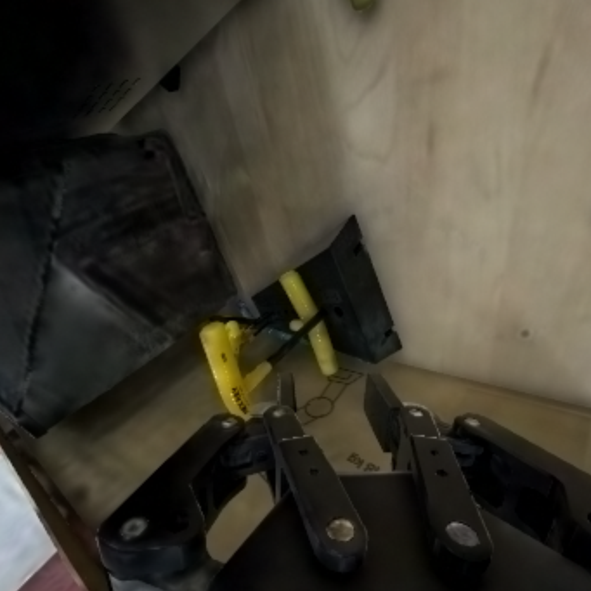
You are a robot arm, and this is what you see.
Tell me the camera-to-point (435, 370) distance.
36.0 cm
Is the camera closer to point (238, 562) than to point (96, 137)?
yes
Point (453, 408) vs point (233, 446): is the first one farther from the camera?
yes
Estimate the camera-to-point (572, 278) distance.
25.7 cm
